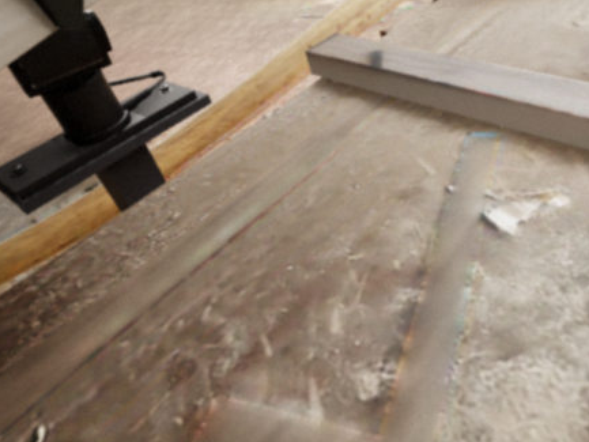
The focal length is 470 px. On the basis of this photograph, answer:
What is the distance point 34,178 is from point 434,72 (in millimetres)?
402

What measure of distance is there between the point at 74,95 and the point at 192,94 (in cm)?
12.5

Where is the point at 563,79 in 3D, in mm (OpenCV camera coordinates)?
(233, -123, 370)

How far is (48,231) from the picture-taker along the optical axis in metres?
1.37

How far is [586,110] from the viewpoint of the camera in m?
0.33

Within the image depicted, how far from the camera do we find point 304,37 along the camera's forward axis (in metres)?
1.36

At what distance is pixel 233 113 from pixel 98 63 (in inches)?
34.67

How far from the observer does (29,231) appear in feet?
4.51

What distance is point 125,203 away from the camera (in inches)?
23.42

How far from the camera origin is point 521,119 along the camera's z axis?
37.1 cm

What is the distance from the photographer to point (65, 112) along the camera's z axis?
508mm

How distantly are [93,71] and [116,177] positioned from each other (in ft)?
0.40

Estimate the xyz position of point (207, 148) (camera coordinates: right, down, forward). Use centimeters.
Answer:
(-24.2, -21.5, 140.6)

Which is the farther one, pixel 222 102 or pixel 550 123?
pixel 222 102

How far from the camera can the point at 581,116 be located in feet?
1.08

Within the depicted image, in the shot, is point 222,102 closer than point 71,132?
No

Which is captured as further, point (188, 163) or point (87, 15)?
point (188, 163)
